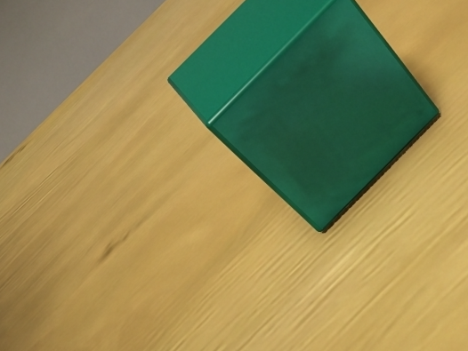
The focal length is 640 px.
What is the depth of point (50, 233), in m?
0.329
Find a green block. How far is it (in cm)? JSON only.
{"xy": [310, 106], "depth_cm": 16.9}
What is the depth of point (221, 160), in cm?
25.8
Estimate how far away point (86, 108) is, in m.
0.438
